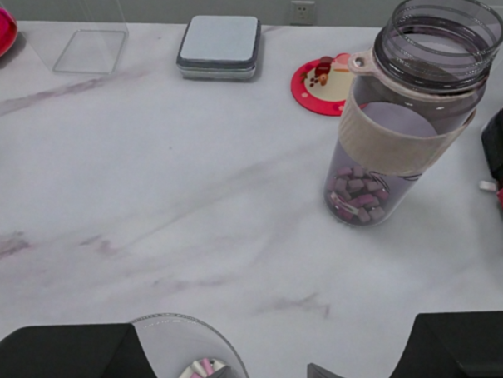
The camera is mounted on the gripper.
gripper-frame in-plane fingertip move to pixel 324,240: right by 68mm, down by 36mm
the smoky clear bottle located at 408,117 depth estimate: 193mm
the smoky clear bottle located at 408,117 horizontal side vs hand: right
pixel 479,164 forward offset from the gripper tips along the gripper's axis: 256mm
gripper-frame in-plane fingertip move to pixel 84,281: left by 176mm, down by 69mm
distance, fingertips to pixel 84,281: 245mm
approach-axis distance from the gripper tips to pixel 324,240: 186mm
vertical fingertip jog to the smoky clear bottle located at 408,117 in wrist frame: up by 102mm
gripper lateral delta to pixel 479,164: right by 257mm
